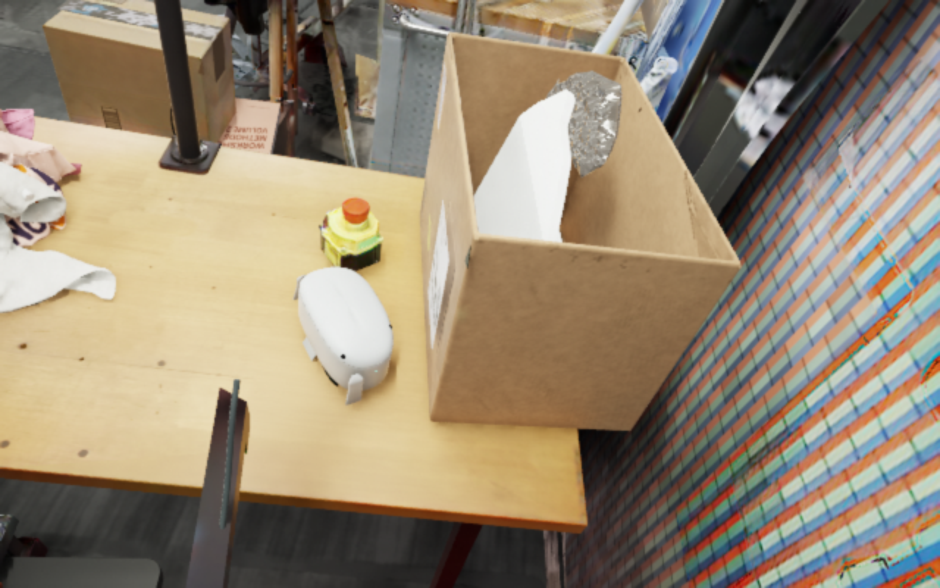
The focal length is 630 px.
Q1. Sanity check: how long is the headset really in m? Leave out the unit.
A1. 0.169

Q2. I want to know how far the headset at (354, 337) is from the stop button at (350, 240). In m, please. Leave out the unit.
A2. 0.173

